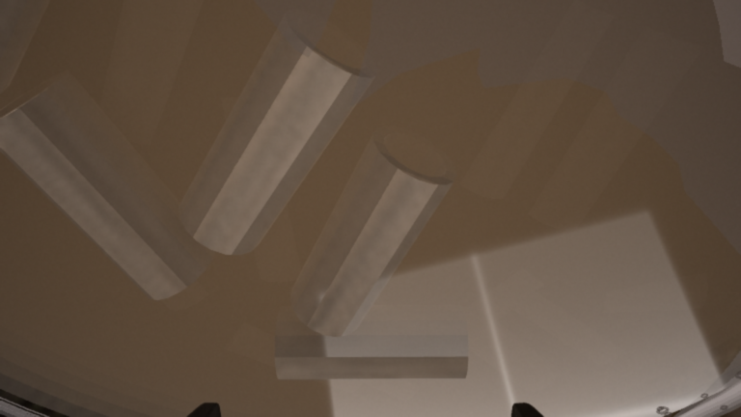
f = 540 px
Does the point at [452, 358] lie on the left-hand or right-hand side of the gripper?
right
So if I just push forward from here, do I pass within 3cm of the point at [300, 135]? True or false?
false
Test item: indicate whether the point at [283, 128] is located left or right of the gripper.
left
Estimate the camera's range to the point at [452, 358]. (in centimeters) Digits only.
12.0
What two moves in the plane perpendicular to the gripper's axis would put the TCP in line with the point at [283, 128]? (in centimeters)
1.3 left and 5.7 up
